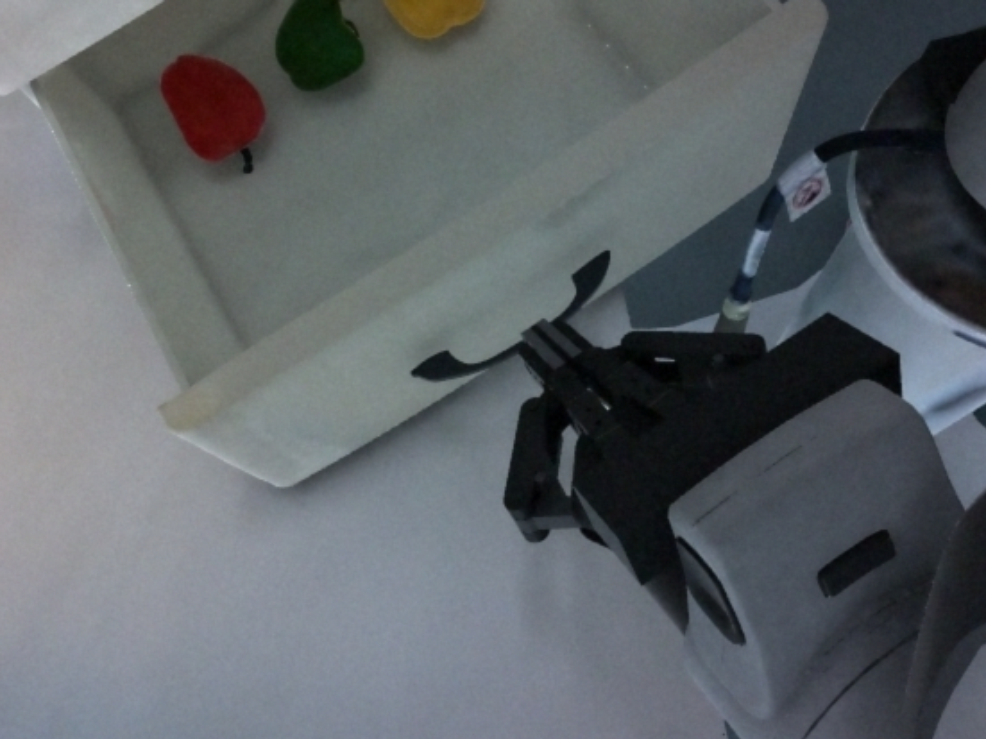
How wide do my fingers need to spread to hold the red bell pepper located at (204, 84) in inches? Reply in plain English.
I'd say 3.0in.
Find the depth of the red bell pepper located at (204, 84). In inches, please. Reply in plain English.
Its depth is about 22.8in.
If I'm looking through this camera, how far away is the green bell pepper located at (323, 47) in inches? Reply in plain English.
22.7in from the camera.
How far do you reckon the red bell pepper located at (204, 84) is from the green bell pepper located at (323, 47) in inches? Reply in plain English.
It's about 3.5in.
